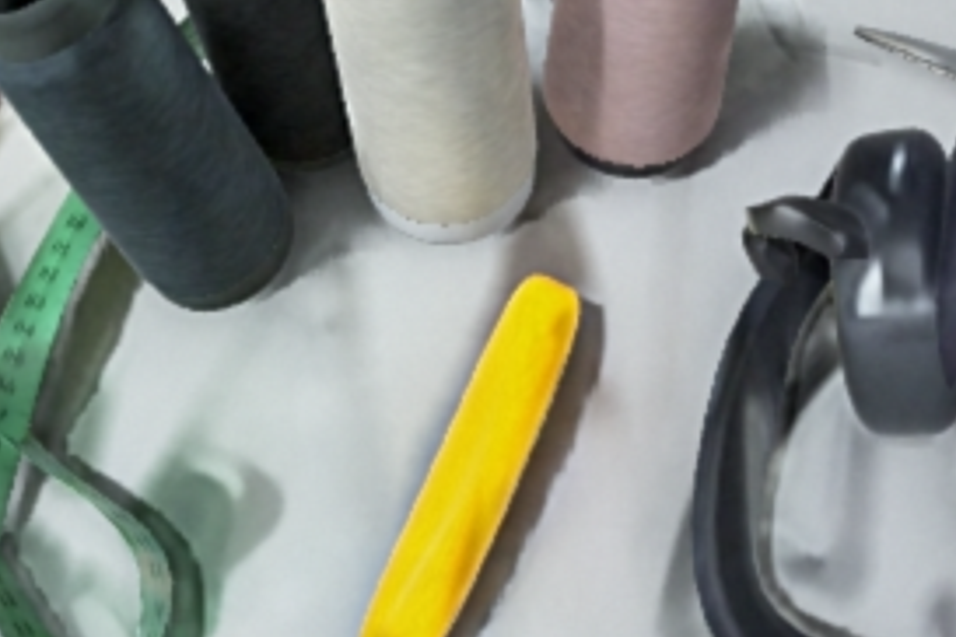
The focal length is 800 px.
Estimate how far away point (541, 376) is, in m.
0.182
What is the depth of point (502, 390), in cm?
18.0
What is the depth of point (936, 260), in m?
0.136
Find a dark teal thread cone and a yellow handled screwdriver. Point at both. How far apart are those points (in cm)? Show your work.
Dark teal thread cone: at (85, 8), depth ≈ 13.9 cm
Yellow handled screwdriver: at (449, 551), depth ≈ 16.8 cm
Gap in the image plane ≈ 13.3 cm
Depth gap = 16.8 - 13.9 = 2.9 cm
Straight-line distance = sqrt(gap in the image plane^2 + depth gap^2) = sqrt(13.3^2 + 2.9^2) = 13.6 cm
